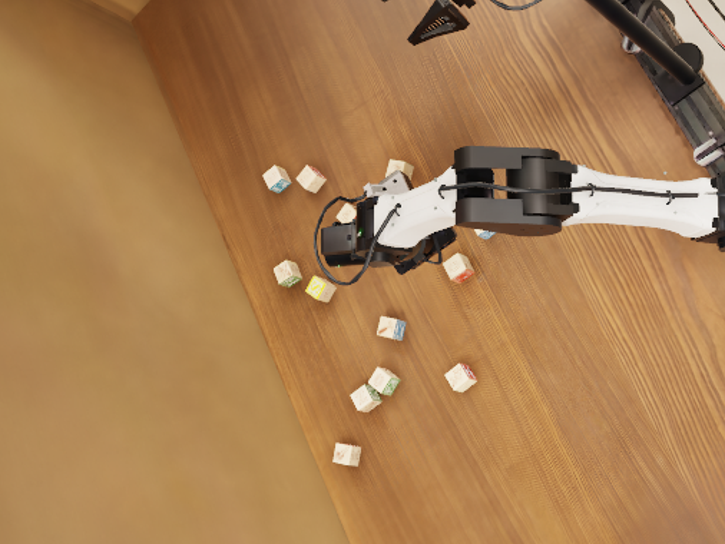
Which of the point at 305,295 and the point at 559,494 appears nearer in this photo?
the point at 559,494

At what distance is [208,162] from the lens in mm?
2198

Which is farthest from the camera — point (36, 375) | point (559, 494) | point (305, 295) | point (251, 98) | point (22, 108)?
point (251, 98)

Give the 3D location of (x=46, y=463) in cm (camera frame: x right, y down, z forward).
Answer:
(-37.5, 22.7, 146.6)

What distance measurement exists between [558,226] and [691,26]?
1297 mm

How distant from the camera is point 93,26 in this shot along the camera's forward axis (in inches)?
88.01

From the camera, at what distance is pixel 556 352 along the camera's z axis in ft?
5.83

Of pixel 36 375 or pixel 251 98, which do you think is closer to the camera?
pixel 36 375

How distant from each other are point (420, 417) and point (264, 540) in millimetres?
311

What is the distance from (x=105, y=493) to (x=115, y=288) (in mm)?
377

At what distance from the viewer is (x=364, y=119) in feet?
6.67

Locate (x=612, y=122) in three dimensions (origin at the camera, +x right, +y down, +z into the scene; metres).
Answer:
(0.358, -0.214, 1.797)

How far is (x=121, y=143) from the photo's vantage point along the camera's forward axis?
2063mm

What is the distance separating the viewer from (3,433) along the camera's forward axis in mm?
1438

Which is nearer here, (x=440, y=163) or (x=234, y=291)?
(x=440, y=163)

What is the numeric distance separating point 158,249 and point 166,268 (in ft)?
0.12

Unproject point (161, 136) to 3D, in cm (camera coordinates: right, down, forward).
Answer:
(-35.5, -23.8, 219.3)

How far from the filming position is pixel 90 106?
2056mm

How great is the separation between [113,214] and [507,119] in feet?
2.03

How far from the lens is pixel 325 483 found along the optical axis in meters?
1.94

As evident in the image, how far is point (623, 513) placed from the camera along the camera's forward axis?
1.68 meters

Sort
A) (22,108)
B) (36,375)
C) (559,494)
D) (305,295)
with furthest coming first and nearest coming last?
(305,295), (22,108), (559,494), (36,375)

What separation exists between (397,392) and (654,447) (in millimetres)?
411
